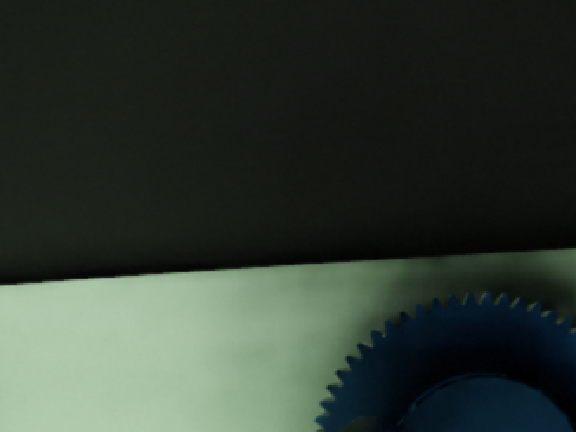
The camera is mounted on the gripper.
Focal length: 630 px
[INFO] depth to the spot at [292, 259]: 0.137 m.
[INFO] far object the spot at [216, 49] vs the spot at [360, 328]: The spot at [216, 49].
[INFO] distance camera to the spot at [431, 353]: 0.109 m.
